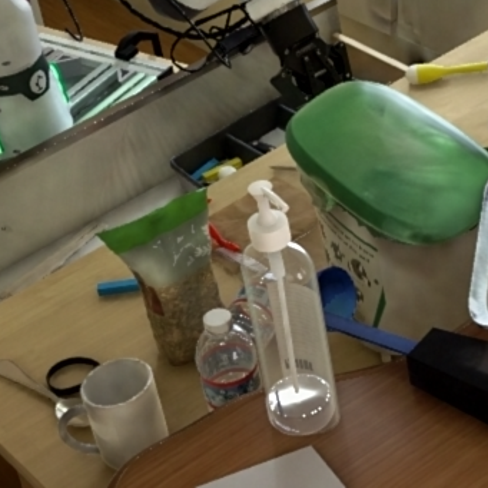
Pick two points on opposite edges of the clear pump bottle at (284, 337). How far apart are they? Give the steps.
Real size ~ 6.9 cm
Opposite edges: (256, 343), (326, 330)
Apparent size = sqrt((326 - 256)**2 + (343 - 330)**2) = 71 px
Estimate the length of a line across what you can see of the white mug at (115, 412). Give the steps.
Real size ~ 11.5 cm
Opposite edges: (67, 446), (155, 385)
Apparent size = sqrt((155 - 67)**2 + (446 - 385)**2) = 107 px
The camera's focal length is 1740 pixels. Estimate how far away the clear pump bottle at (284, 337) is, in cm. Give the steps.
Distance from the camera = focal length * real size / apparent size = 1740 * 6.9 / 71 = 169.1 cm
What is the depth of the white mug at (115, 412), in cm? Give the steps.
Distance from the camera = focal length * real size / apparent size = 1740 * 11.5 / 107 = 187.0 cm
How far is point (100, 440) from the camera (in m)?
1.845
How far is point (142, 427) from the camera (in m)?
1.833
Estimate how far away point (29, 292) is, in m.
2.186
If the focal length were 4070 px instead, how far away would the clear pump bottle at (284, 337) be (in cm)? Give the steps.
Distance from the camera = focal length * real size / apparent size = 4070 * 6.9 / 71 = 395.5 cm
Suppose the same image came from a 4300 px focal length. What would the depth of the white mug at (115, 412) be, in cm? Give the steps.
Distance from the camera = focal length * real size / apparent size = 4300 * 11.5 / 107 = 462.1 cm
